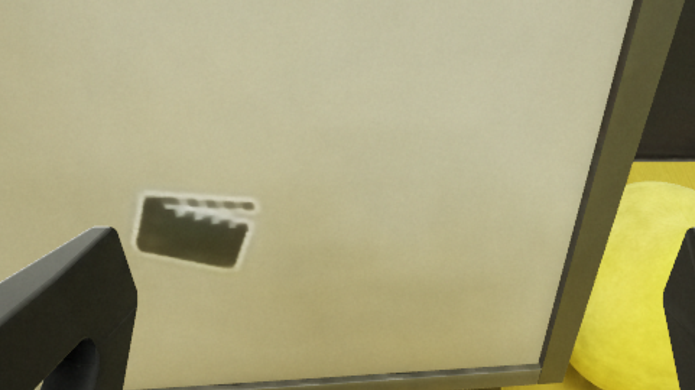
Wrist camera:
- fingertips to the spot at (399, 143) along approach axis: 157 mm
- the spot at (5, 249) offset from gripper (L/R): Left by 165 mm
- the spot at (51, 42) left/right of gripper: Left
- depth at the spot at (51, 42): 231 mm
